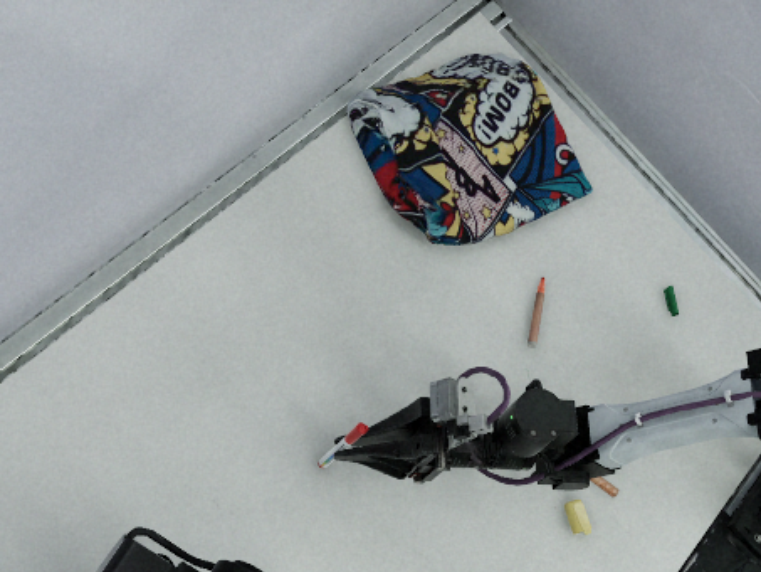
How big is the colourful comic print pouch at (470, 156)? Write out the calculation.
Actual span ≈ 24.4 cm
Endpoints: (430, 70), (507, 233)
Span in pixels = √((507 − 430)² + (233 − 70)²) = 180 px
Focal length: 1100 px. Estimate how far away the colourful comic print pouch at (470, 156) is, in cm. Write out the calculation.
Distance from the camera = focal length × actual span / span in pixels = 1100 × 24.4 / 180 = 149.1 cm
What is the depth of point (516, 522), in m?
1.31
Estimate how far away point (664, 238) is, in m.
1.55
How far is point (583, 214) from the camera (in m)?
1.50
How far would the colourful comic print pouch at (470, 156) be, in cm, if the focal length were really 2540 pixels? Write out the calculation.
Distance from the camera = focal length × actual span / span in pixels = 2540 × 24.4 / 180 = 344.3 cm
